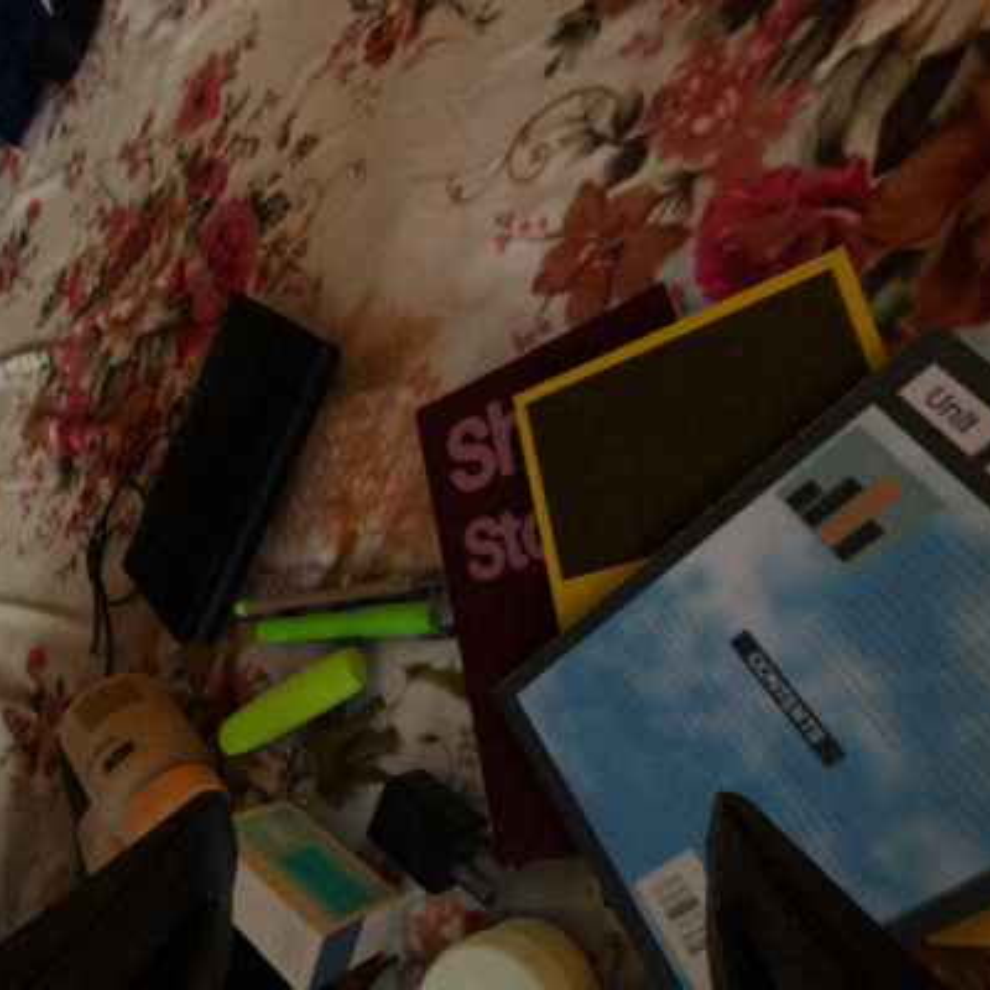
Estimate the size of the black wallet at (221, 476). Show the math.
Actual span ≈ 18.8 cm
Edges: (161, 619), (289, 319)
Span in the image = √((289 - 161)² + (619 - 319)²) = 326 px
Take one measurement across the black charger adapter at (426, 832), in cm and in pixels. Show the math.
Actual span ≈ 5.8 cm
Edges: (380, 797), (494, 883)
Span in the image = √((494 - 380)² + (883 - 797)²) = 143 px
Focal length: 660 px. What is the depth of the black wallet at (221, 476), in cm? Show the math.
Depth = focal length × actual span / span in the image = 660 × 18.8 / 326 = 38.1 cm
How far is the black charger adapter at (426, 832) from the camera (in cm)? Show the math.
Depth = focal length × actual span / span in the image = 660 × 5.8 / 143 = 26.8 cm
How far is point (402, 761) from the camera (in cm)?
30.2
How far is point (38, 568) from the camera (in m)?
0.55
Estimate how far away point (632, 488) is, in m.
0.22
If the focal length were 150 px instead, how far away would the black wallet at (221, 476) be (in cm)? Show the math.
Depth = focal length × actual span / span in the image = 150 × 18.8 / 326 = 8.7 cm
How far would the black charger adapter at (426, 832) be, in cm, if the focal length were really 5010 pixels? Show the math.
Depth = focal length × actual span / span in the image = 5010 × 5.8 / 143 = 203.2 cm
